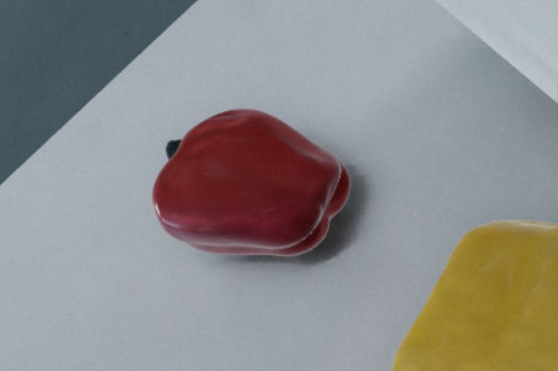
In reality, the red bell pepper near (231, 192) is 6.2 cm wide.
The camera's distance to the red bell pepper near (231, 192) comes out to 31.4 cm.
